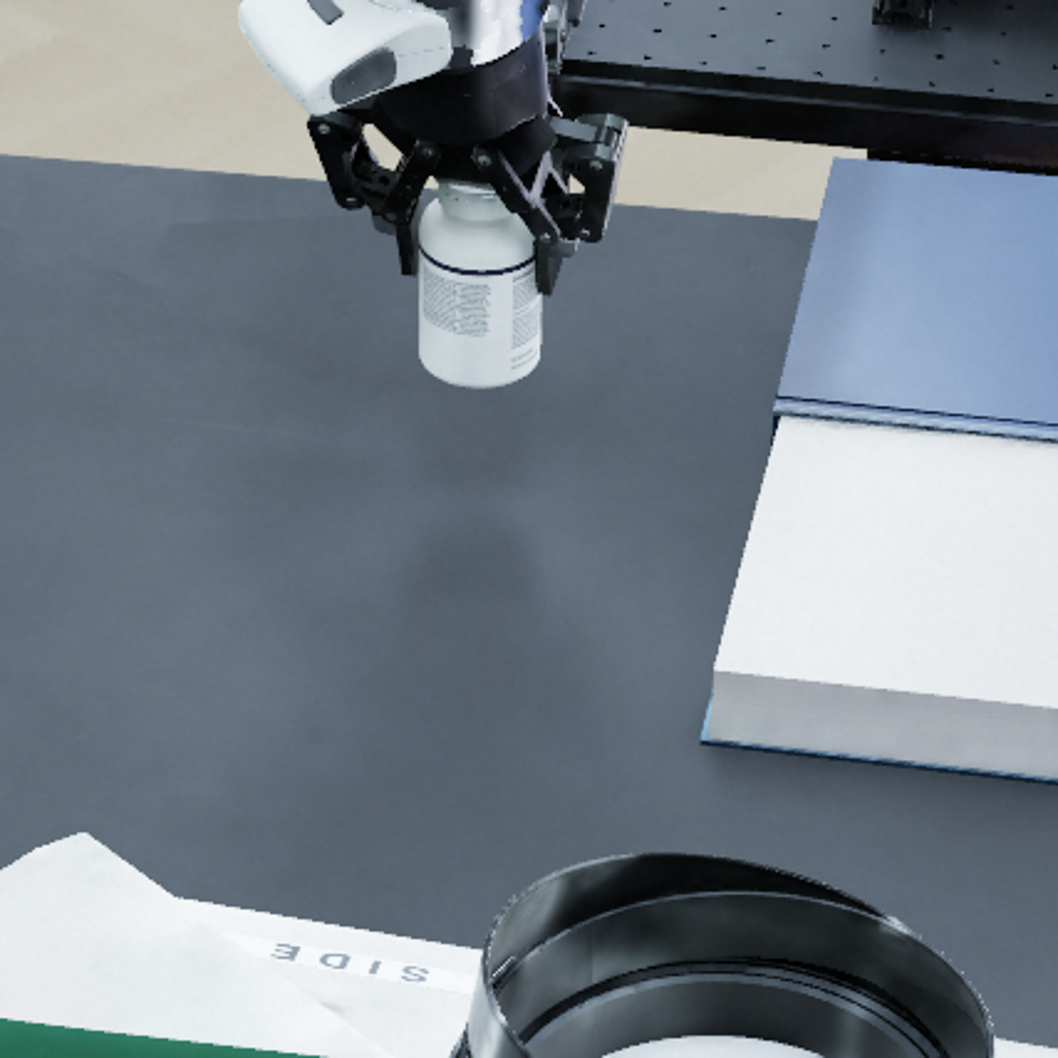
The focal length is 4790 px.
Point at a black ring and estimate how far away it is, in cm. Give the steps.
Position in the image: (779, 965)
Edges: (480, 955), (943, 955)
Span in pixels = 943 - 480 = 463 px
Actual span ≈ 16.9 cm
Depth = focal length × actual span / span in pixels = 4790 × 16.9 / 463 = 174.8 cm
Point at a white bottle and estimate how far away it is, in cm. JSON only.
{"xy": [457, 333], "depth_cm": 217.7}
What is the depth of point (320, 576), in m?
2.220
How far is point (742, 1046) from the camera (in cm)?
180.6
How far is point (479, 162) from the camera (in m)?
2.102
